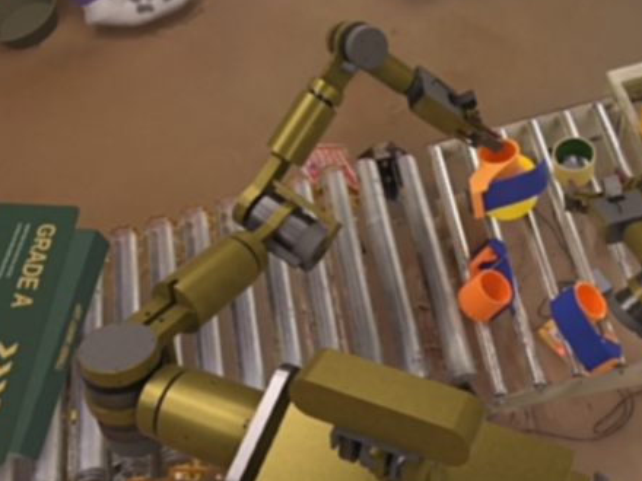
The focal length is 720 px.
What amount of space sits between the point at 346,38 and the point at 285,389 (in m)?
0.540

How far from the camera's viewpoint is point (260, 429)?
792 mm

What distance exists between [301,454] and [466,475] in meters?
0.172

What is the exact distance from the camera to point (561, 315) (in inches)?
47.72

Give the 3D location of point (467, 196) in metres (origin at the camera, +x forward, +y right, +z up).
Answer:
(1.257, 0.262, 0.079)

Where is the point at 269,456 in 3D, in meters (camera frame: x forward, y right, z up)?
(0.756, -0.051, -0.225)

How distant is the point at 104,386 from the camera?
89.2 cm

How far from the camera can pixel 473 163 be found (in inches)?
57.27

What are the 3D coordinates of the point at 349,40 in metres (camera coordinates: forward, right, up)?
(1.069, 0.045, 0.294)

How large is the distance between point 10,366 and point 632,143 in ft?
4.144

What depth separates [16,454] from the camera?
1300 mm

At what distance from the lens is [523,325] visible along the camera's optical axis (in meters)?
1.259

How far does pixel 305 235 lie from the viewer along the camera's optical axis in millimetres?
1092

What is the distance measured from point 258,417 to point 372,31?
1.926ft

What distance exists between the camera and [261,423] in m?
0.795

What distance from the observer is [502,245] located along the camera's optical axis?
4.331ft
